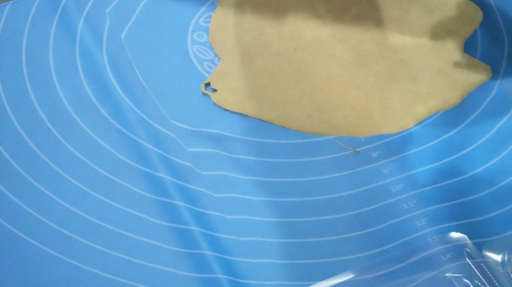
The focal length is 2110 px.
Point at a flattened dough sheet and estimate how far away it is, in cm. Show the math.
Pixel: (287, 57)
Opposite edges: (210, 22), (465, 53)
Apparent size = sqrt((465 - 210)**2 + (53 - 22)**2) = 257 px
Actual size ~ 12.3 cm
Distance = focal length * actual size / apparent size = 2110 * 12.3 / 257 = 101.0 cm
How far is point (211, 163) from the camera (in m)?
0.93
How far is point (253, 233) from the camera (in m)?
0.90
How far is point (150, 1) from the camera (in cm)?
102.9
